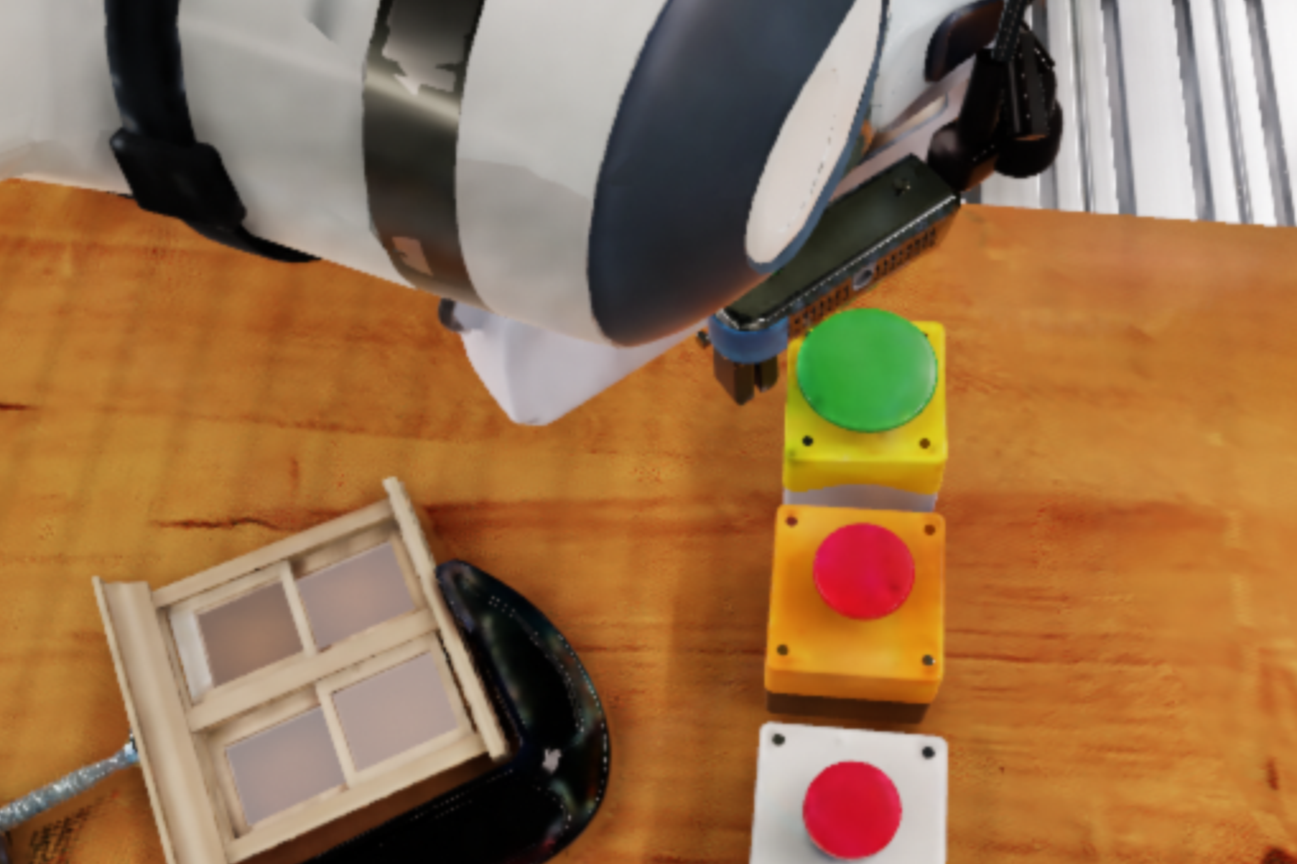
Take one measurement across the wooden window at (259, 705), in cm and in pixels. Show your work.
Actual size: about 14.8 cm
Edge pixels: (137, 747), (466, 637)
Size in pixels = sqrt((466 - 137)^2 + (747 - 637)^2) = 347 px
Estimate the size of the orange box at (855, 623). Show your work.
Actual size: about 9.3 cm
Edge pixels: (850, 718), (863, 510)
Size in pixels = sqrt((863 - 850)^2 + (718 - 510)^2) = 208 px
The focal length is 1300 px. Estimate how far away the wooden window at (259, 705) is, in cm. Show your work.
Distance from the camera = focal length * actual size / size in pixels = 1300 * 14.8 / 347 = 55.4 cm
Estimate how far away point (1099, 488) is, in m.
0.613
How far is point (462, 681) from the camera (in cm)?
56.7
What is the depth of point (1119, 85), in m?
0.730
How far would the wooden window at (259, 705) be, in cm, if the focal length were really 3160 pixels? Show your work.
Distance from the camera = focal length * actual size / size in pixels = 3160 * 14.8 / 347 = 134.8 cm
